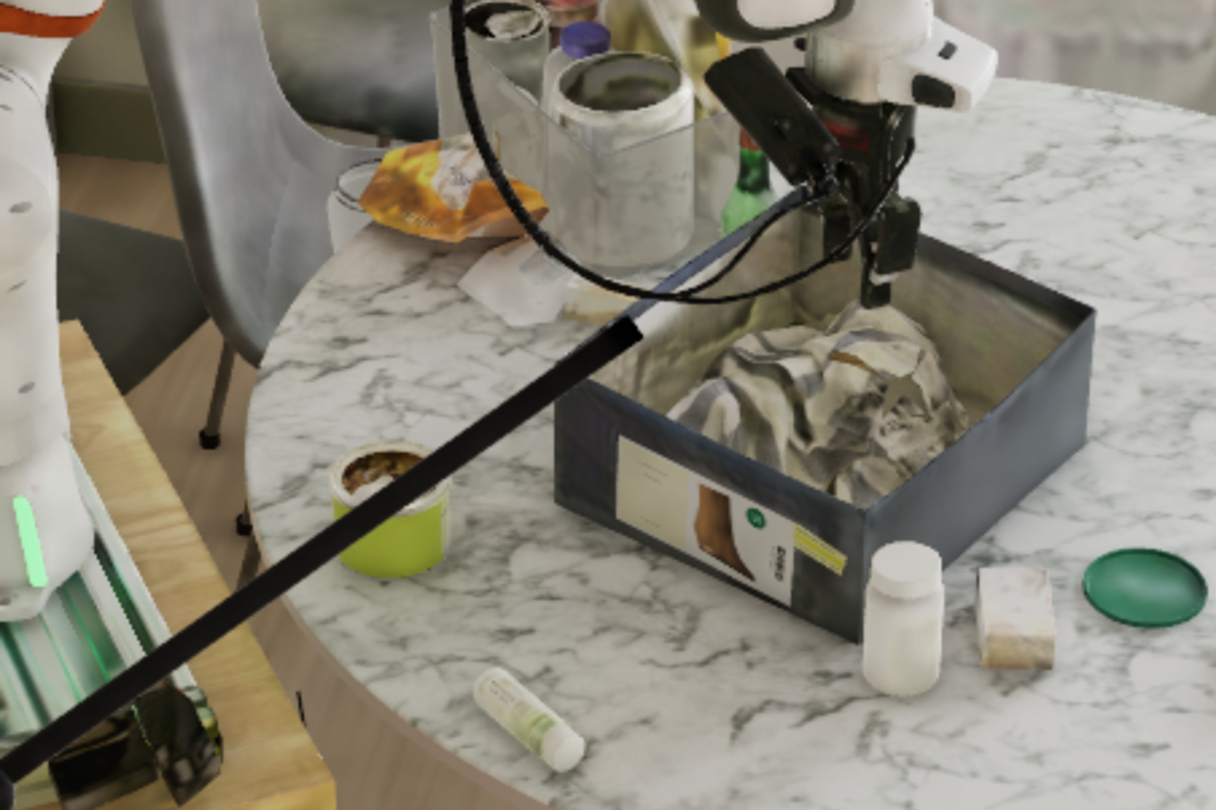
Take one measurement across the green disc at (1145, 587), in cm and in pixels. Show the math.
Physical span ~ 9.0 cm
Opposite edges: (1081, 587), (1207, 587)
Span in the image = 1207 - 1081 = 126 px
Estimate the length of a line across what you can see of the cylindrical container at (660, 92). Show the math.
Physical span ~ 11.1 cm
Opposite edges: (554, 119), (686, 75)
Span in the image = sqrt((686 - 554)**2 + (119 - 75)**2) = 139 px
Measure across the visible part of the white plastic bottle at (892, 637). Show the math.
Physical span ~ 5.2 cm
Opposite edges: (864, 636), (941, 639)
Span in the image = sqrt((941 - 864)**2 + (639 - 636)**2) = 77 px
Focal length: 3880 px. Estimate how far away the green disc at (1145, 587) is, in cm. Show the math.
Distance from the camera = focal length * physical span / span in the image = 3880 * 9.0 / 126 = 277.1 cm
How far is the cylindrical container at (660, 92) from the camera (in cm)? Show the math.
Distance from the camera = focal length * physical span / span in the image = 3880 * 11.1 / 139 = 309.8 cm
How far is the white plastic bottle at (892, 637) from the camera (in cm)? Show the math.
Distance from the camera = focal length * physical span / span in the image = 3880 * 5.2 / 77 = 262.0 cm
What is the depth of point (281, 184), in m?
3.630
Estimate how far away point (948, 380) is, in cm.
293.9
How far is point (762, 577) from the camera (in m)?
2.708
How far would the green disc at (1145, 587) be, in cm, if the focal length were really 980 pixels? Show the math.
Distance from the camera = focal length * physical span / span in the image = 980 * 9.0 / 126 = 70.0 cm
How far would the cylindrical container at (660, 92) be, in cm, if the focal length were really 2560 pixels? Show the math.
Distance from the camera = focal length * physical span / span in the image = 2560 * 11.1 / 139 = 204.4 cm
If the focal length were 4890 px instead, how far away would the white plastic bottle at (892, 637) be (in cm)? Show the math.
Distance from the camera = focal length * physical span / span in the image = 4890 * 5.2 / 77 = 330.2 cm
